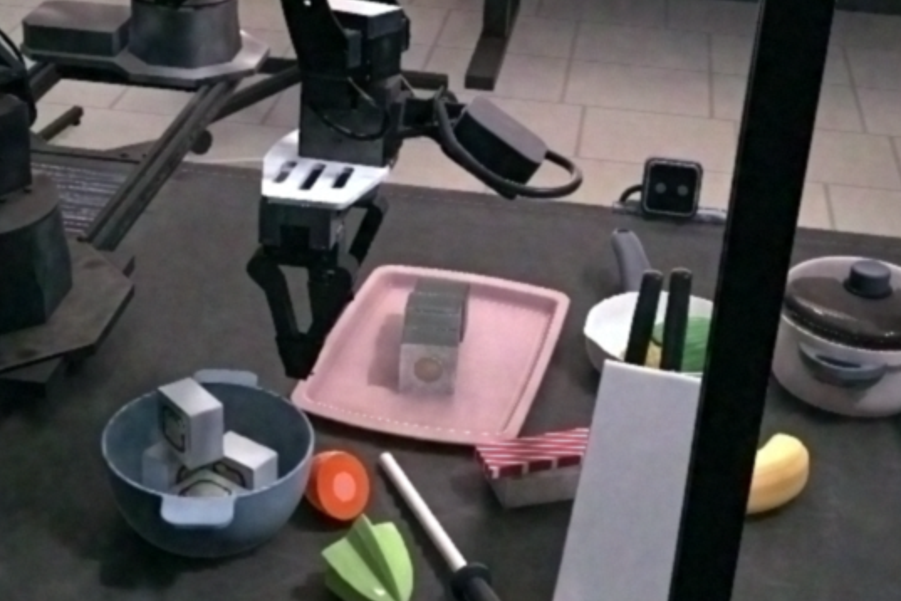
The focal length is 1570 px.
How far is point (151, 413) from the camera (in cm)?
92.7
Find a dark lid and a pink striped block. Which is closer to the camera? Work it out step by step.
Dark lid: pixel (828, 303), depth ≈ 102.8 cm
Pink striped block: pixel (526, 482), depth ≈ 92.2 cm
Compare the depths: 92.2 < 102.8
Closer: pink striped block
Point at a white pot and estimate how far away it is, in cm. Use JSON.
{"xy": [869, 393], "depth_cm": 101.8}
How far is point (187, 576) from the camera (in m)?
0.86
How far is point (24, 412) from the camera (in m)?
1.00
